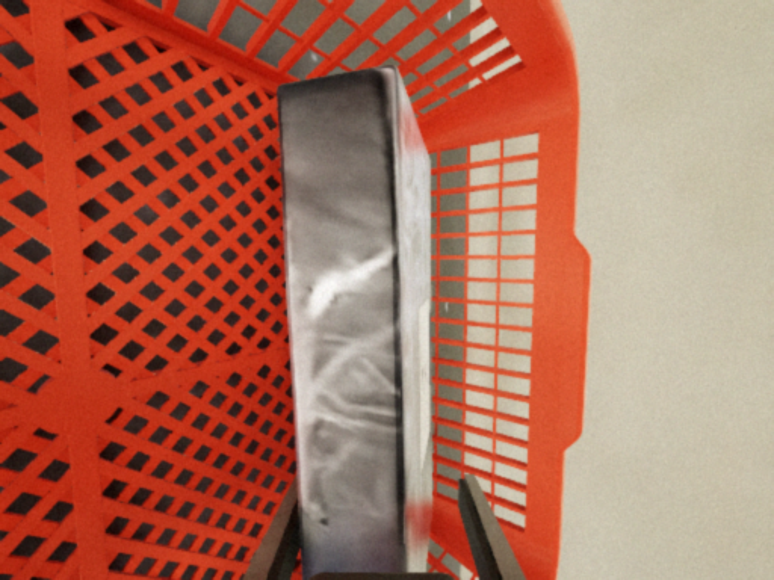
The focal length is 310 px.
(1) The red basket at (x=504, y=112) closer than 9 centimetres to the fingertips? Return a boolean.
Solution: False
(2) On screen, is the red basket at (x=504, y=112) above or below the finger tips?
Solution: Above
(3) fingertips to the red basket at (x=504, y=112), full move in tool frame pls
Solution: Right: 5.8 centimetres, up: 16.7 centimetres, forward: 3.8 centimetres
